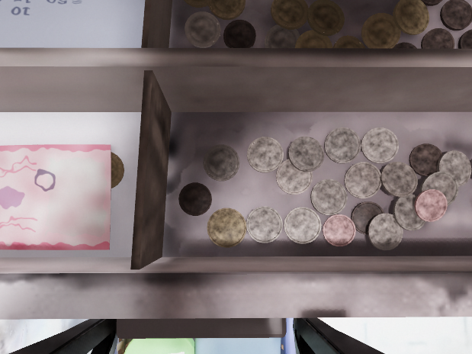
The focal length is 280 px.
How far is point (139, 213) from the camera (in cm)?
13.1
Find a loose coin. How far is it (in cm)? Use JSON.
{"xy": [377, 142], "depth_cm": 18.2}
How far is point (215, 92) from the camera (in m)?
0.16
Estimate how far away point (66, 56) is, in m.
0.13
